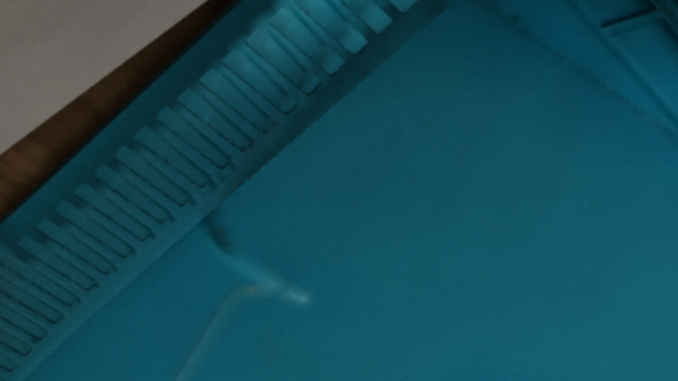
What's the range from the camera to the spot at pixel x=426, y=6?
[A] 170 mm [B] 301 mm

[A] 170 mm

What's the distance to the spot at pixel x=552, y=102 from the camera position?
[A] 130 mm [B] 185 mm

[B] 185 mm

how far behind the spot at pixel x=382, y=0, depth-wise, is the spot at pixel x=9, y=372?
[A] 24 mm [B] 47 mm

[B] 47 mm

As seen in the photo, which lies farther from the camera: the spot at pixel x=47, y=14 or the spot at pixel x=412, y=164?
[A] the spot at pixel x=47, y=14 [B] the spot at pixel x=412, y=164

[B] the spot at pixel x=412, y=164

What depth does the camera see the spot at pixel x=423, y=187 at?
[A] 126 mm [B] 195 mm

[B] 195 mm

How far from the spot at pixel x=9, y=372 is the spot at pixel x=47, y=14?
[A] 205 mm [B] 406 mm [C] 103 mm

[C] 103 mm

